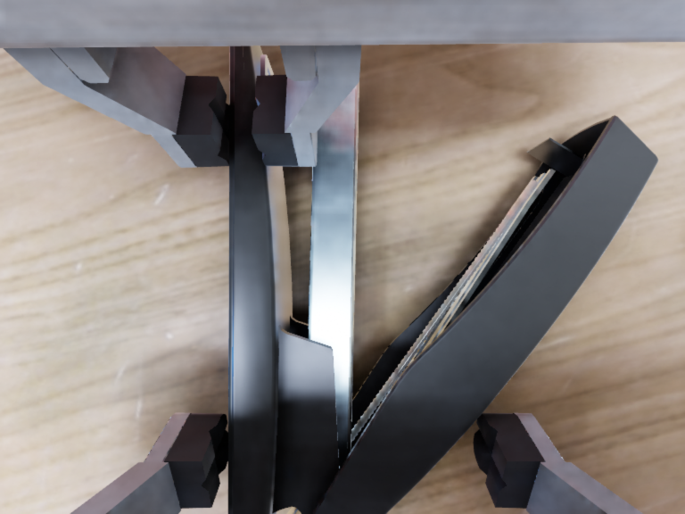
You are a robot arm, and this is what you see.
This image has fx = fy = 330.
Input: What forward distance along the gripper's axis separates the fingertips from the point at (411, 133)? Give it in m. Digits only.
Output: 0.062
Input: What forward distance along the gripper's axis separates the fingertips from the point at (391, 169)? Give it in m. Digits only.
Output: 0.056
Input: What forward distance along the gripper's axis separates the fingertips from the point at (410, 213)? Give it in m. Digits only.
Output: 0.049
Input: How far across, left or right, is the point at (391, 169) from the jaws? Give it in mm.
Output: right: 16
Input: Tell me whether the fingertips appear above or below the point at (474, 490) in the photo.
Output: above
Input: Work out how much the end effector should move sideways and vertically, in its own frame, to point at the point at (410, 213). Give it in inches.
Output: right: 0.9; up: 2.2
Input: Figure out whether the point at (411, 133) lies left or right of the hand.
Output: right
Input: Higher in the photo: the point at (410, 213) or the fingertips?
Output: the point at (410, 213)
